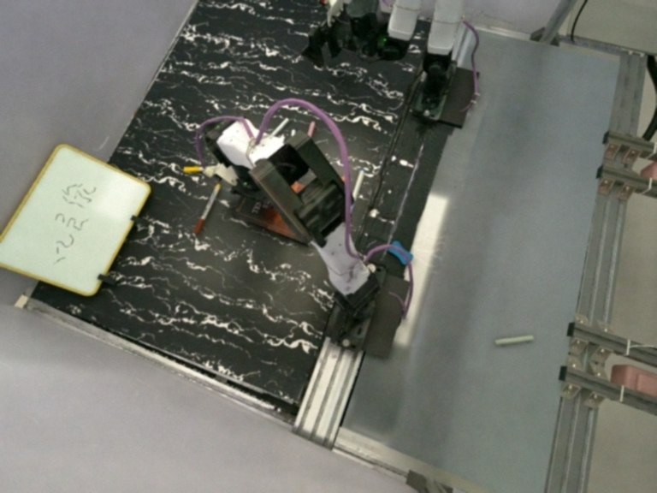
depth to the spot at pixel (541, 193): 90.4 centimeters.
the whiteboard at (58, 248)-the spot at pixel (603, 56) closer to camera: The whiteboard at (58, 248).
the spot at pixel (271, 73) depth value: 105.4 centimeters.
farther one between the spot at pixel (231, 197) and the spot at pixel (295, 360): The spot at pixel (231, 197).
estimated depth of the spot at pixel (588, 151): 93.2 centimeters.
